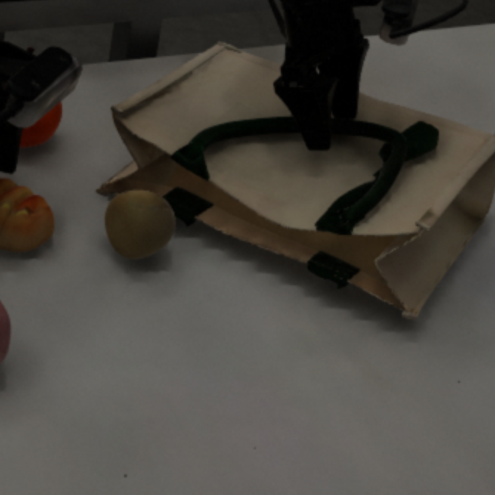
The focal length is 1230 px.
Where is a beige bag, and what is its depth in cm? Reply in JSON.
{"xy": [342, 203], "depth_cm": 104.8}
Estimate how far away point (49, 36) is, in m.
2.891
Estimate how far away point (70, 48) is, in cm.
286.4
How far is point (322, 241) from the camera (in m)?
1.079
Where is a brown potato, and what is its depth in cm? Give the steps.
Location: (145, 229)
Endpoints: (105, 224), (175, 224)
Span in the image = 175 − 105 = 70 px
Real span ≈ 6.0 cm
Distance = focal length × real span ÷ span in the image = 1230 × 6.0 ÷ 70 = 105.4 cm
